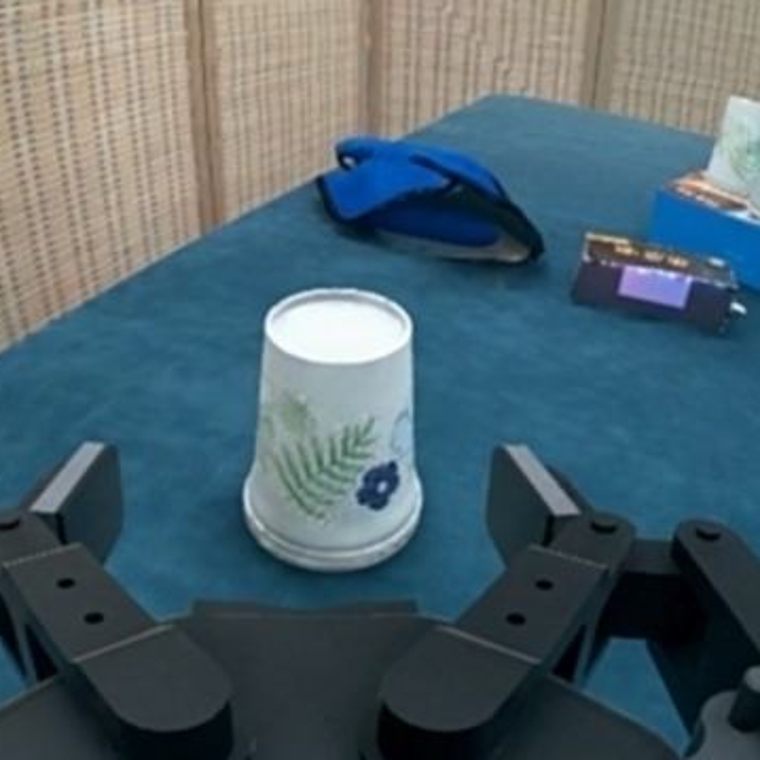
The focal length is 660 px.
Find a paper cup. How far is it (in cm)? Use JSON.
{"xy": [333, 394], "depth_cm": 20.7}
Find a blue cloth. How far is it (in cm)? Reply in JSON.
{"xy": [428, 210], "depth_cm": 48.4}
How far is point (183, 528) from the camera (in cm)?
25.6
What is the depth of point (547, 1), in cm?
119.6
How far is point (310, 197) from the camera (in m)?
0.588
